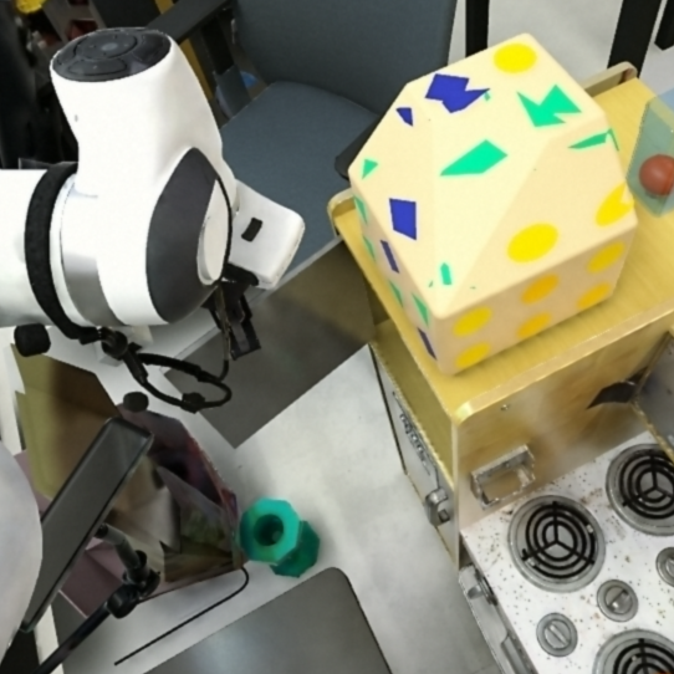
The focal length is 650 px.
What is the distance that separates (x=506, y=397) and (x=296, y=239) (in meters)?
0.225

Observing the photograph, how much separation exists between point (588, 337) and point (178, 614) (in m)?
1.278

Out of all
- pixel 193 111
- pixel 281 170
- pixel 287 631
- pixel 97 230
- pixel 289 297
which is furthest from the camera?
pixel 281 170

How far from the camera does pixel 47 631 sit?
1555mm

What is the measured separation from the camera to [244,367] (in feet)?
2.458

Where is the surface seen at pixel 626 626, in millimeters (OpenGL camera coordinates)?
(387, -387, -856)

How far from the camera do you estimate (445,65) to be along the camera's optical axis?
1156 millimetres

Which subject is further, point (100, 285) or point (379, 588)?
point (379, 588)

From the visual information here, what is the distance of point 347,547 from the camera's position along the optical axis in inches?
59.92

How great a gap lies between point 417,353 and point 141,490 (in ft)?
2.202

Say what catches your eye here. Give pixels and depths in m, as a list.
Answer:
- green stand [295,544]: 1.334 m
- coloured block [507,182]: 0.479 m

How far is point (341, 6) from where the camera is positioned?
129.4 cm

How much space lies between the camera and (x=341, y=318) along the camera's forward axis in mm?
816

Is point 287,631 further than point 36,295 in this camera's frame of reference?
Yes

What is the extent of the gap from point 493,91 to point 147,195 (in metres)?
0.289

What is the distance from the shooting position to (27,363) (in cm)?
121.5

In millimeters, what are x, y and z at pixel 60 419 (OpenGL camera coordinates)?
(-489, -146, -1182)

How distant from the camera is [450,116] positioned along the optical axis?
1.633 feet
